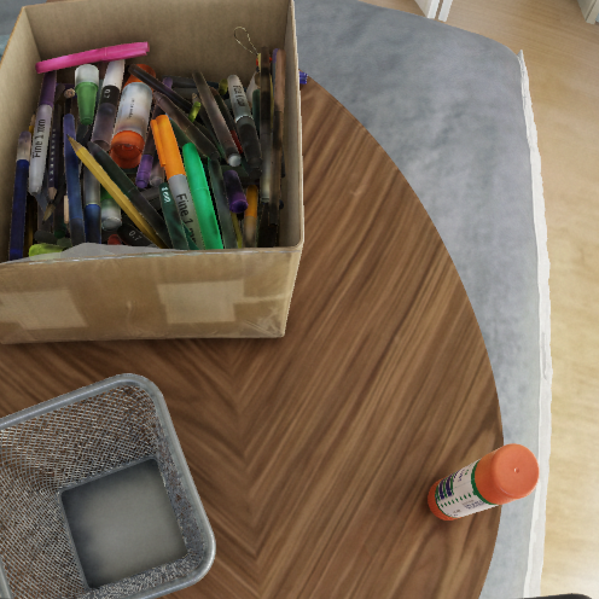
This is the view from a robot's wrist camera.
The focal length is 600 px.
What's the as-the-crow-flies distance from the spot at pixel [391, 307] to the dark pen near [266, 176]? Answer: 4.9 inches or so.
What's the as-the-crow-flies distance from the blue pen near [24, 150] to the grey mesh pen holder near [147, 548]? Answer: 11.2 inches or so.
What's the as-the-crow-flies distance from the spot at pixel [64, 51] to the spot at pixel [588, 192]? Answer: 68.4 inches or so.
